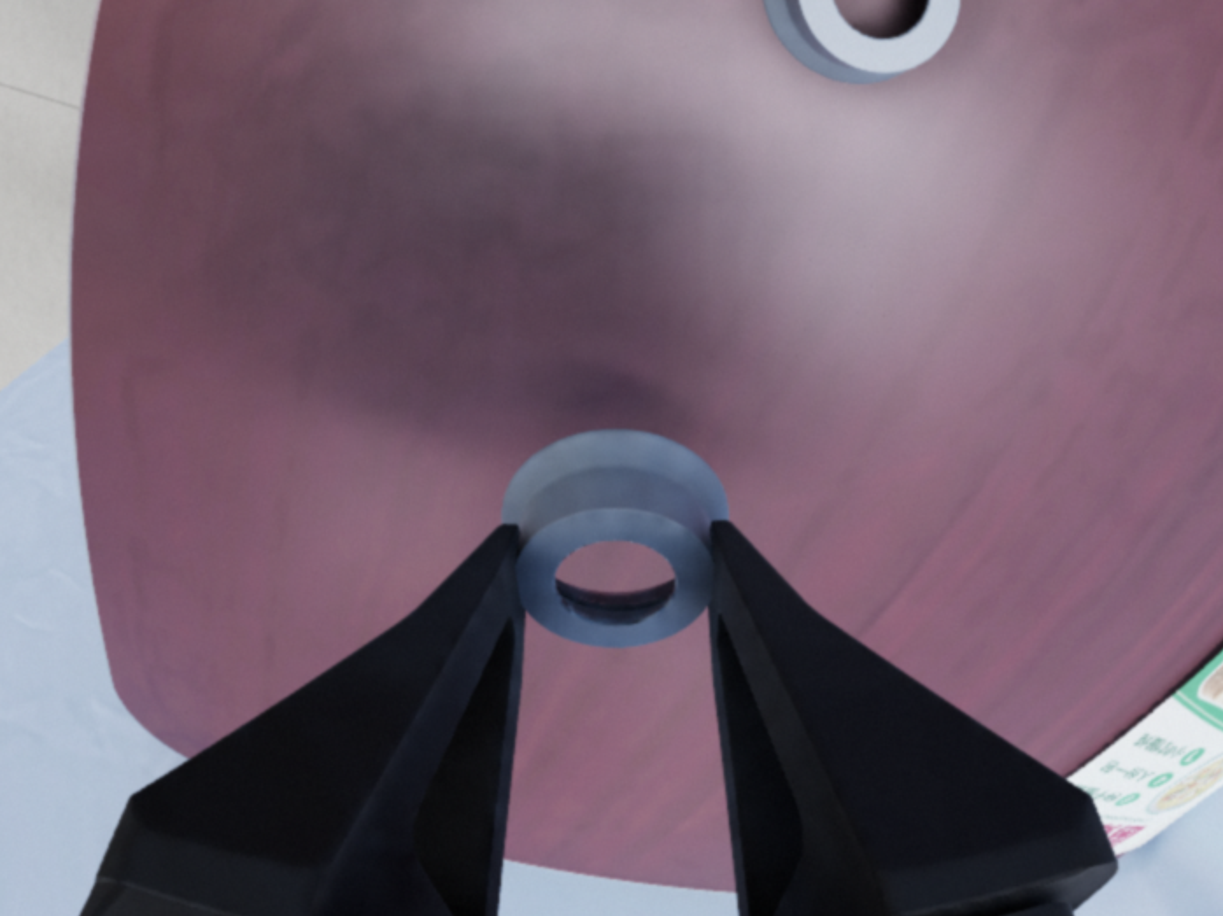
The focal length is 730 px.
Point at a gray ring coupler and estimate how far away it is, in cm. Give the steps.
Position in the image: (638, 493)
Edges: (518, 538), (710, 538)
Size in the image = 710 - 518 = 192 px
Real size ~ 2.8 cm
Distance from the camera = focal length * real size / size in the image = 730 * 2.8 / 192 = 10.6 cm
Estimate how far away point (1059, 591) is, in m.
0.196
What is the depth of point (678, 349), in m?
0.160
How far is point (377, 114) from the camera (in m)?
0.137
